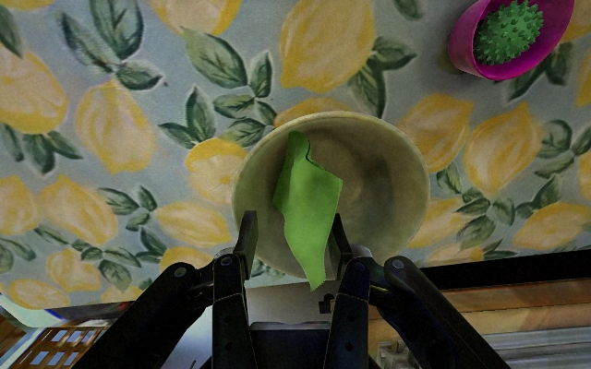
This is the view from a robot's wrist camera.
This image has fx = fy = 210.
<question>camera to the point at 41,148 distance pls</question>
<answer>About 19.5 cm from the camera.</answer>
<question>depth from camera for the green spiky ball at 490,34</question>
<answer>Maybe 13.9 cm.</answer>
<question>Compute the depth of the green sachet at 298,189 in camera coordinates.</question>
<answer>Roughly 14.2 cm from the viewpoint.</answer>
